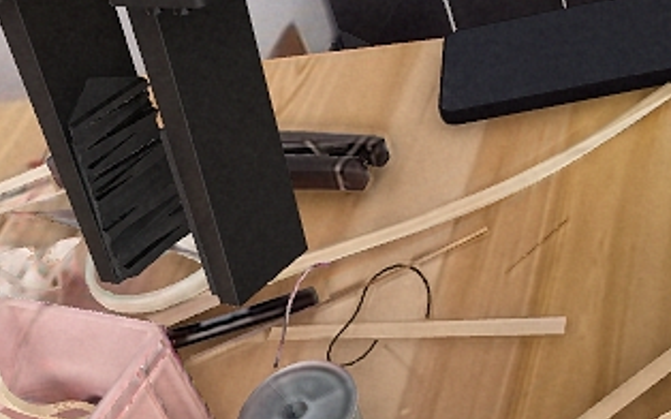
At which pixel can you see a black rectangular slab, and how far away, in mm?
(575,41), 677 mm

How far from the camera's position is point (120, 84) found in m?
0.343

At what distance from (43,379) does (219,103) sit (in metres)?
0.306

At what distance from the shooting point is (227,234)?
318 millimetres

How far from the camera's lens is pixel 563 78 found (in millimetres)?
656

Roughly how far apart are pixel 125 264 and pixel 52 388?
0.257 metres

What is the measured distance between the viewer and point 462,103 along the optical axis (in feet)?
2.188

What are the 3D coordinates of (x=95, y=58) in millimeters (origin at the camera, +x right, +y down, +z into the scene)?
(-59, -37, 338)

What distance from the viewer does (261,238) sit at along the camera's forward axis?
1.078 feet

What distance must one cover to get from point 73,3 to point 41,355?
278mm

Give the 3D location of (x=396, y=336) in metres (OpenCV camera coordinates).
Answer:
(0.026, 0.054, 0.566)

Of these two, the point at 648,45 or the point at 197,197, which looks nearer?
the point at 197,197

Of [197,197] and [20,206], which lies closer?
[197,197]

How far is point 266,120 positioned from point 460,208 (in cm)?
30.2

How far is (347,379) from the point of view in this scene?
50.0 cm

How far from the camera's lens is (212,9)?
1.002 ft

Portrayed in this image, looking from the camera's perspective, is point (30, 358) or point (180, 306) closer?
point (30, 358)

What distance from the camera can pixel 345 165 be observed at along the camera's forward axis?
0.647m
